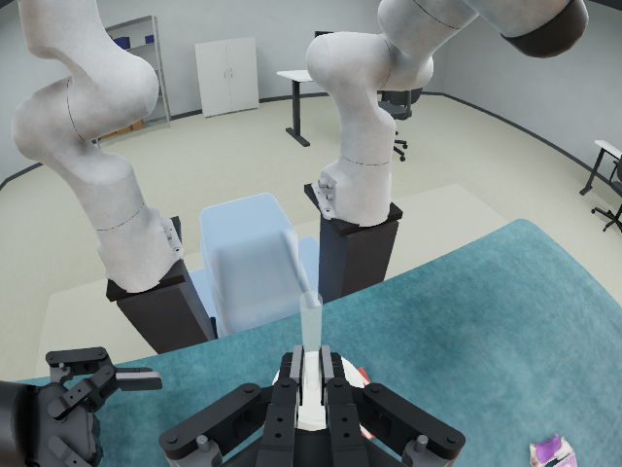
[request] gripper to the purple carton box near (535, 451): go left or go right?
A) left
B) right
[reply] B
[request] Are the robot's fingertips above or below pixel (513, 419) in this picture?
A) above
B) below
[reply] A
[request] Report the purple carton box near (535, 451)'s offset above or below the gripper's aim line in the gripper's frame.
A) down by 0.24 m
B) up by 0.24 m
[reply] A
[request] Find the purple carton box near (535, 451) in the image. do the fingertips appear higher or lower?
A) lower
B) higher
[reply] B
